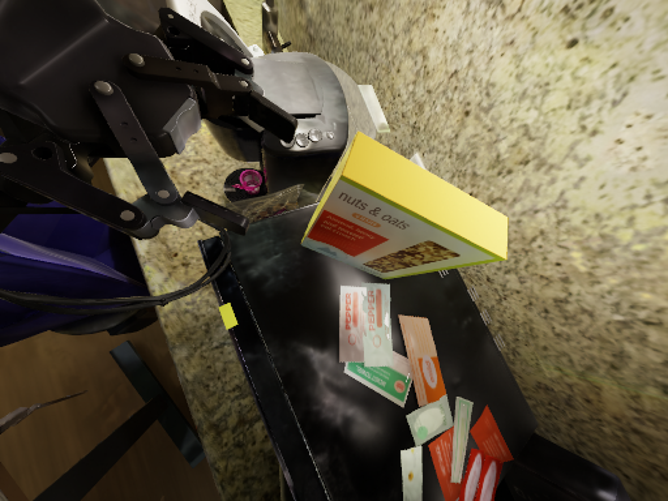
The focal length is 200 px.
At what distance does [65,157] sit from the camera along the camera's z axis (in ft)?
0.316

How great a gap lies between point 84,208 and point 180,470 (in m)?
1.599

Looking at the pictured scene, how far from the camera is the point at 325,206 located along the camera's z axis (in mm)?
152

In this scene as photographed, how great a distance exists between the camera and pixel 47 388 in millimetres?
927

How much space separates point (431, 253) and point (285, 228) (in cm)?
17.9

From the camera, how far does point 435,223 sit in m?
0.128

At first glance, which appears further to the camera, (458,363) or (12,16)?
(458,363)

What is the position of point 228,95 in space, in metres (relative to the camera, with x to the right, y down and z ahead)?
(-0.075, -0.110, 0.140)

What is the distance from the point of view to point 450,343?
30.1cm

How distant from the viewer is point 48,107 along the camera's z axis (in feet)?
0.307

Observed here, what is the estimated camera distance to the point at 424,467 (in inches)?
9.74

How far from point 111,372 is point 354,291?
1.491 m

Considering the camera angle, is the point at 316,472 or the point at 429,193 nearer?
the point at 429,193

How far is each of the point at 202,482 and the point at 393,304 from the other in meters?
1.535

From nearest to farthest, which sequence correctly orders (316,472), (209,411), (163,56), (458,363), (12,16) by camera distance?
1. (12,16)
2. (163,56)
3. (316,472)
4. (458,363)
5. (209,411)

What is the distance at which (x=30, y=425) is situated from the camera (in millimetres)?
886

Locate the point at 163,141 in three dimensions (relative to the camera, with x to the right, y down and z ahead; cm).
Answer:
(-10.1, -6.4, 11.6)

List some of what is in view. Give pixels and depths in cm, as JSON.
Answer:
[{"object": "packet", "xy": [461, 441], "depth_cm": 26.3}]
